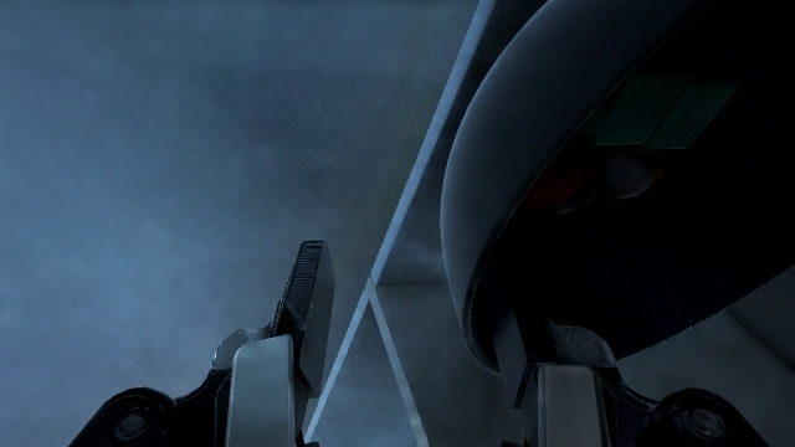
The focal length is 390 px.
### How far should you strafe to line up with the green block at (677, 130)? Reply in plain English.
With respect to the gripper tips, the lateral displacement of the green block at (677, 130) is 0.10 metres right.

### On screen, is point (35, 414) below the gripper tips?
Yes.

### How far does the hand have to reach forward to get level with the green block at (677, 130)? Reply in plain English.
To be level with the green block at (677, 130), the gripper must still advance 0.05 metres.

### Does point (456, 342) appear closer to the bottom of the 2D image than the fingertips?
Yes.

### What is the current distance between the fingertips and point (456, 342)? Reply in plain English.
The straight-line distance between the gripper tips and point (456, 342) is 0.09 metres.

